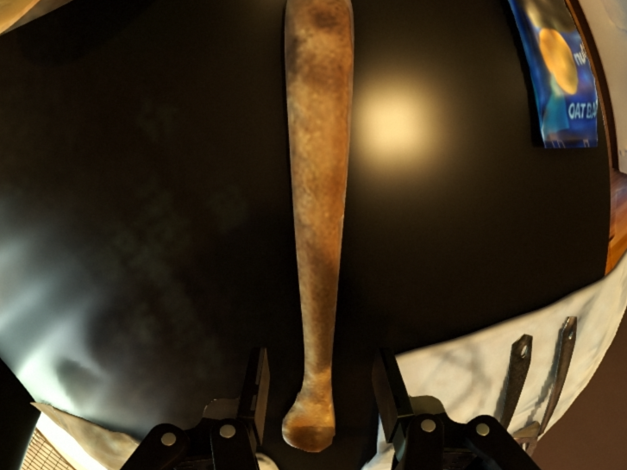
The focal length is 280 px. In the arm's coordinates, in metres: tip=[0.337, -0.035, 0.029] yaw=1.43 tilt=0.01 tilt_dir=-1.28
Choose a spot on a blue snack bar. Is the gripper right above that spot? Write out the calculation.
Blue snack bar: at (569, 104)
Going straight down, the gripper lands at: (321, 335)
Offset right in the image: about 0.121 m
Offset up in the image: about 0.126 m
Image right, in the arm's axes = (cos(yaw), sin(yaw)) = (cos(1.43), sin(1.43)) = (0.140, 0.990)
Image up, in the arm's axes = (-sin(yaw), cos(yaw)) = (-0.990, 0.140)
Move = offset right * image right + offset up * image up = 0.121 * (0.140, 0.990) + 0.126 * (-0.990, 0.140) = (-0.108, 0.137) m
Target = tip + move = (0.337, -0.035) + (-0.108, 0.137) = (0.229, 0.102) m
Length of the move = sqrt((-0.108)^2 + 0.137^2) = 0.174 m
Lined up (within 0.02 m)? 0.174 >= 0.02, so no
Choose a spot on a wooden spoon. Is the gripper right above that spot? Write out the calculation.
Wooden spoon: at (305, 26)
Going straight down, the gripper lands at: (321, 335)
Offset right in the image: about -0.008 m
Offset up in the image: about 0.137 m
Image right, in the arm's axes = (cos(yaw), sin(yaw)) = (cos(1.43), sin(1.43)) = (0.140, 0.990)
Image up, in the arm's axes = (-sin(yaw), cos(yaw)) = (-0.990, 0.140)
Move = offset right * image right + offset up * image up = -0.008 * (0.140, 0.990) + 0.137 * (-0.990, 0.140) = (-0.137, 0.011) m
Target = tip + move = (0.337, -0.035) + (-0.137, 0.011) = (0.200, -0.024) m
Length of the move = sqrt((-0.137)^2 + 0.011^2) = 0.137 m
Lined up (within 0.02 m)? 0.137 >= 0.02, so no
